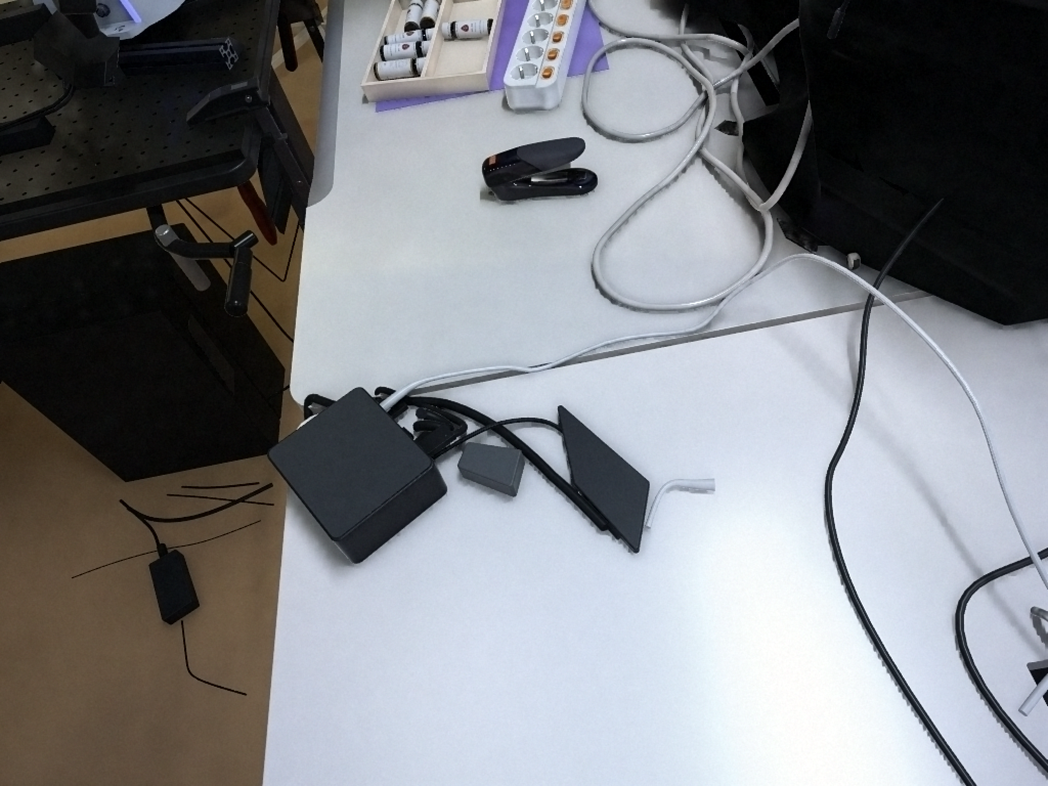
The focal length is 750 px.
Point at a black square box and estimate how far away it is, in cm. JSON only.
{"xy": [385, 469], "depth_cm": 64.6}
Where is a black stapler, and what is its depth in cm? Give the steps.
Pixel: (507, 181)
Edges: (535, 143), (542, 196)
Size in pixels = √((542 − 535)² + (196 − 143)²) = 53 px
Real size ≈ 6.2 cm
Depth = focal length × real size ÷ size in pixels = 750 × 6.2 ÷ 53 = 87.7 cm
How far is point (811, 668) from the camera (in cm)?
54.5
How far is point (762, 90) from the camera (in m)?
1.125
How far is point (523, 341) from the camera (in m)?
0.772
